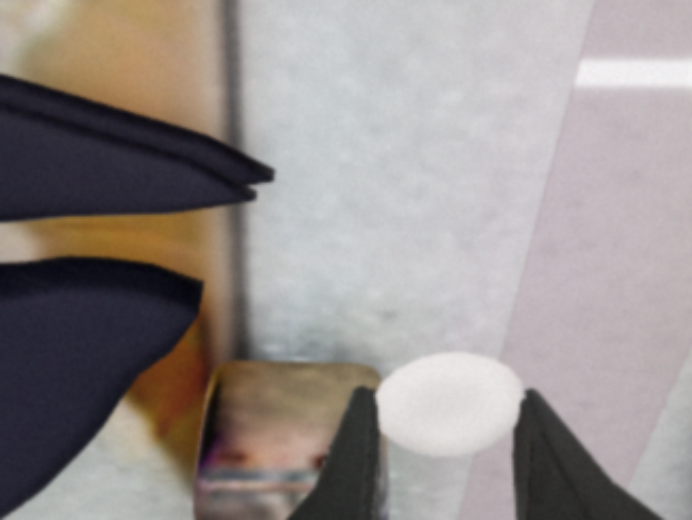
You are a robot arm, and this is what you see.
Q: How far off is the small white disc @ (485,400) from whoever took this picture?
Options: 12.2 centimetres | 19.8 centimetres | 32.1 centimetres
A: 12.2 centimetres
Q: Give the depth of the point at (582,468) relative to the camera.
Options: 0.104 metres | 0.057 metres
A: 0.104 metres
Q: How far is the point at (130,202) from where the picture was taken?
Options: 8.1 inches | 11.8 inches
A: 8.1 inches
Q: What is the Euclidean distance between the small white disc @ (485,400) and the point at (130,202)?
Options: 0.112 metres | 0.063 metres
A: 0.112 metres
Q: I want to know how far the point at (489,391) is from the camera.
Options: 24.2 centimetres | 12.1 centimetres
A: 12.1 centimetres
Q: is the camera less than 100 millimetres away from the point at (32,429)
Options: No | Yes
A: No
